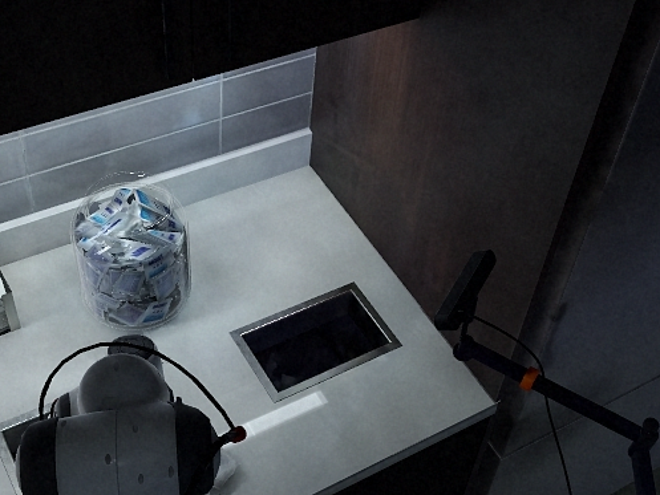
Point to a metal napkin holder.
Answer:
[13, 321]

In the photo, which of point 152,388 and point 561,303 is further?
point 561,303

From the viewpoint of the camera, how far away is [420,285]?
207.5 cm

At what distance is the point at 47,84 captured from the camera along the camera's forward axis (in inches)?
57.32

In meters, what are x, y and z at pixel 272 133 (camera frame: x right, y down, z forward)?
(-0.124, -0.248, 2.260)

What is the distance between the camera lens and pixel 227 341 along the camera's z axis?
2.012m

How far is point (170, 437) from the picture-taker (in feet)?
3.679

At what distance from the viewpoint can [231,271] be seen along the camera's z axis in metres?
2.136

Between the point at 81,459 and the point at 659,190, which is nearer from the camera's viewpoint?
the point at 81,459

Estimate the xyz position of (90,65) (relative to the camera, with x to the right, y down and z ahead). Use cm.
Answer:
(-33.5, -25.5, 147.2)

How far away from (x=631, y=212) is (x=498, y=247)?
0.791 feet

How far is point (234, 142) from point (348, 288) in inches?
15.89

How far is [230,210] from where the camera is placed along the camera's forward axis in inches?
88.74

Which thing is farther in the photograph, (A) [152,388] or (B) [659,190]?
(B) [659,190]

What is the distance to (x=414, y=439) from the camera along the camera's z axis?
1.888 meters

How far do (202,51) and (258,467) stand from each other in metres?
0.739

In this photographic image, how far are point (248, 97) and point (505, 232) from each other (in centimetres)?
68.1

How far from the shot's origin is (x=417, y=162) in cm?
192.1
